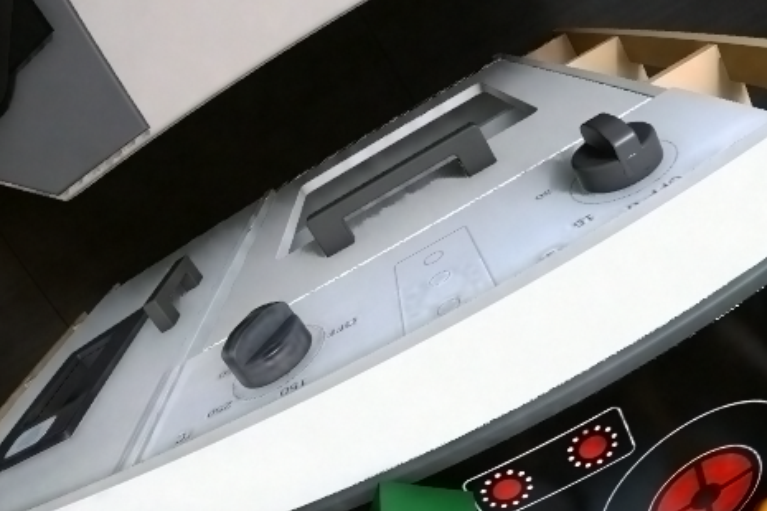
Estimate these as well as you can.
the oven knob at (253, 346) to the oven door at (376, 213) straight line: 15.8 cm
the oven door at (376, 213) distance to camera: 39.0 cm
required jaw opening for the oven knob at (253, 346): 3.9 cm
